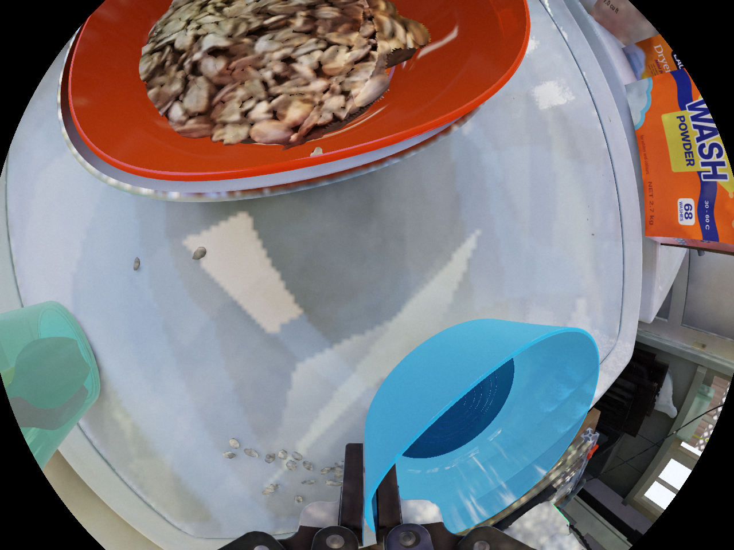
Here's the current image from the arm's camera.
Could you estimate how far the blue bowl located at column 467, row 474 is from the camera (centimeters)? Roughly 11.6 centimeters from the viewpoint.
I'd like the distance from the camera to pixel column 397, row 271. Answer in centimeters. It's about 10.9 centimeters away.
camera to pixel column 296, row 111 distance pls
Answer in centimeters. About 6.1 centimeters.
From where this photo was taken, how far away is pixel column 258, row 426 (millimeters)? Depth: 106 millimeters.
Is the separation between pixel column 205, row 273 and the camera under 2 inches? no
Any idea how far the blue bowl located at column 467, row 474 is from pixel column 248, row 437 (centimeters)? Somewhere around 12.5 centimeters.
